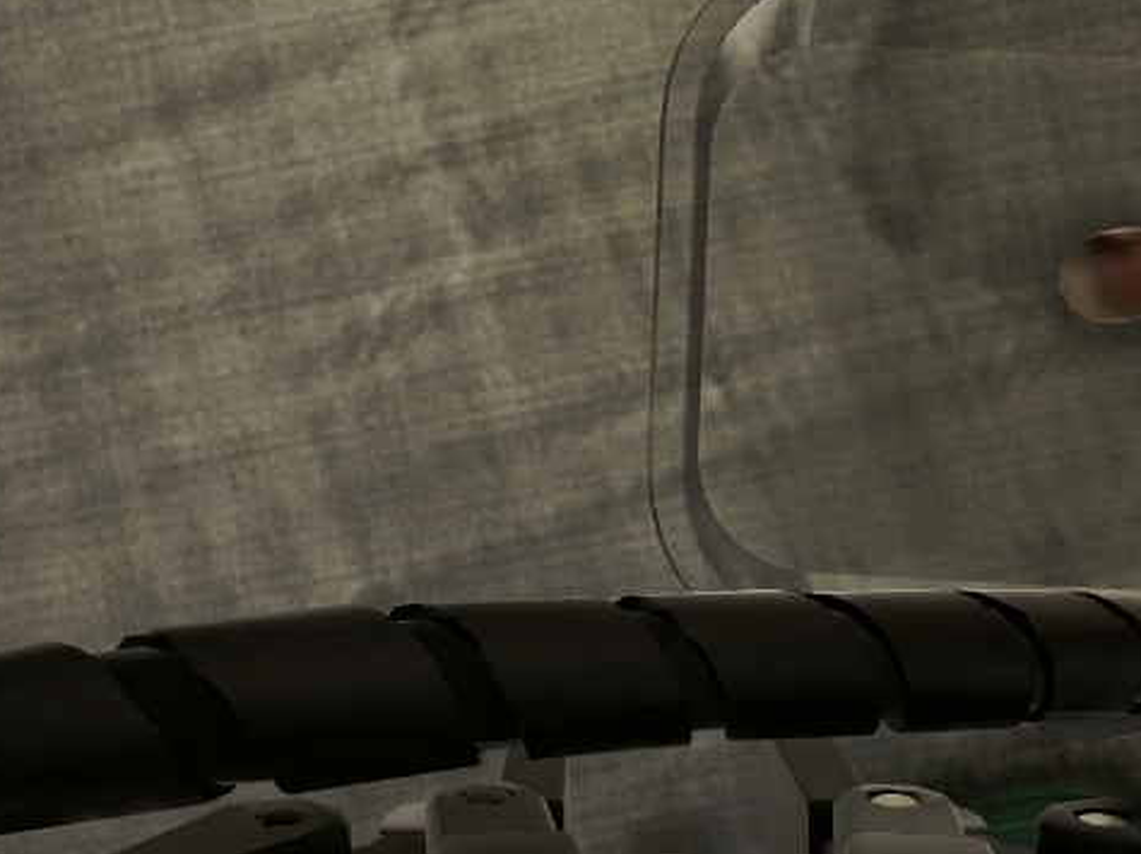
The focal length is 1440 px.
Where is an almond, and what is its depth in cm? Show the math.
Location: (1118, 268)
Opposite edges: (1136, 228), (1136, 317)
Size in pixels = 317 - 228 = 89 px
Actual size ≈ 1.2 cm
Depth = focal length · actual size / size in pixels = 1440 · 1.2 / 89 = 19.4 cm
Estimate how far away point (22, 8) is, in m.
0.201
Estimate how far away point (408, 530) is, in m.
0.199
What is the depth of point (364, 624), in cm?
9.5
